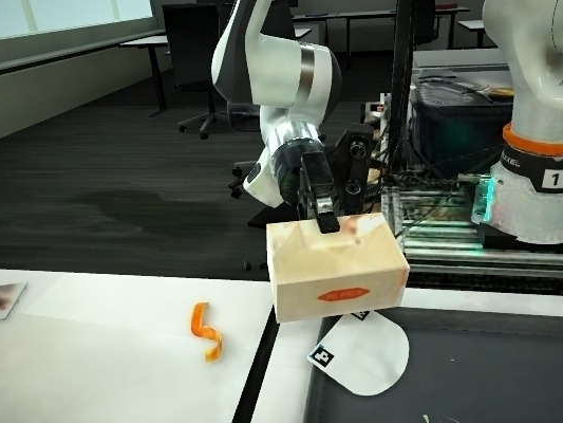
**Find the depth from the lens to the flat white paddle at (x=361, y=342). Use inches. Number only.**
20.2

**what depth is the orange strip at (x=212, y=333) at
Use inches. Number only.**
22.8

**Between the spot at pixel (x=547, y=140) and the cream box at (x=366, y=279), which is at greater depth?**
spot at pixel (x=547, y=140)

